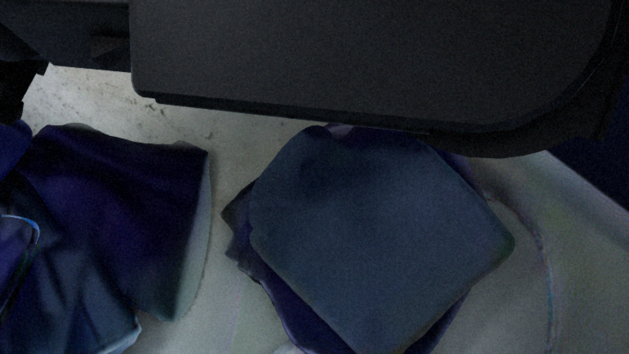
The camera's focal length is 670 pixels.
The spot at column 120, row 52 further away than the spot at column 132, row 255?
No.
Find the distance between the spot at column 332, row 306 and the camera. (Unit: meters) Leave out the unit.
0.529
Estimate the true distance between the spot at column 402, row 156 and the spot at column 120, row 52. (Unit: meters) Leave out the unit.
0.312
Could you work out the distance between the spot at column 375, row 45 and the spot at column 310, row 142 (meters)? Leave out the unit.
0.359
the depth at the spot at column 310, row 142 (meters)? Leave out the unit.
0.570
